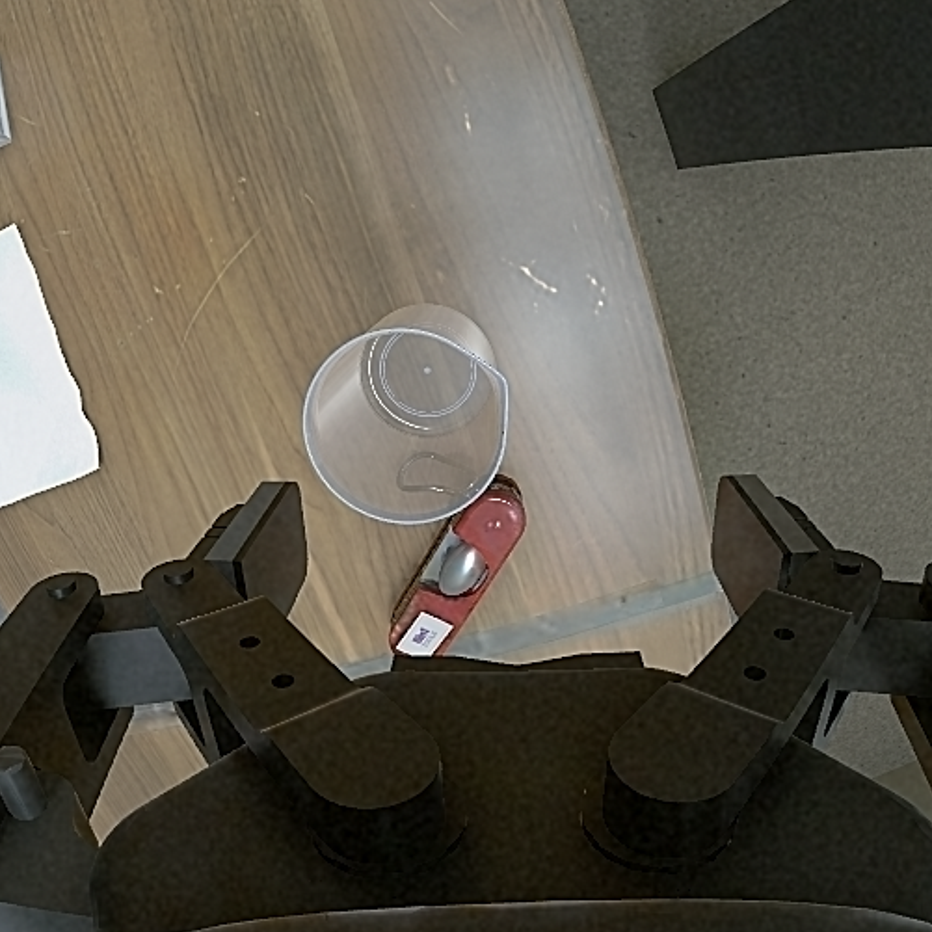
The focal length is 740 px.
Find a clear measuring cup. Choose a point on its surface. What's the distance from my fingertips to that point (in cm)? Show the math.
Where the fingertips would meet: at (509, 511), depth ≈ 15.4 cm
Clear measuring cup: at (402, 393), depth ≈ 36.6 cm
Forward = object depth - fingertip depth = 36.6 - 15.4 = 21.2 cm
Right of the fingertips ≈ -4.5 cm
Down from the fingertips ≈ -3.0 cm
Total distance = √(forward² + right² + down²) = √(21.2² + (-4.5)² + (-3.0)²) = 21.9 cm
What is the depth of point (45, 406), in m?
0.374
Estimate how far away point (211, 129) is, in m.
0.332
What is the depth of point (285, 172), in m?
0.338
